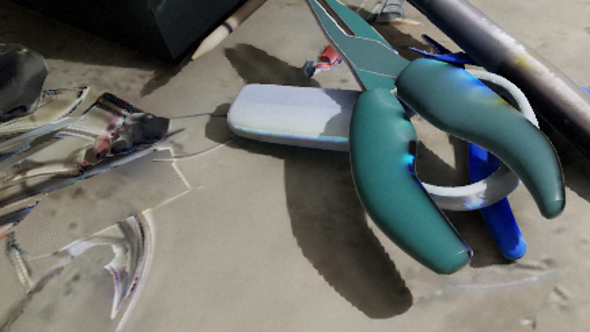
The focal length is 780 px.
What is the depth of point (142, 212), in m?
0.355
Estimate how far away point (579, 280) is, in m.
0.276
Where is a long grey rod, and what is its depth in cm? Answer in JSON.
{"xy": [515, 57], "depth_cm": 31.5}
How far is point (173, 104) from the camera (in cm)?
40.1
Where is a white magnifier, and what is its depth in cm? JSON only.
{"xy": [318, 121], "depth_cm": 33.5}
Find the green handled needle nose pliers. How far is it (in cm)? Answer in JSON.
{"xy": [400, 189], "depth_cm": 28.2}
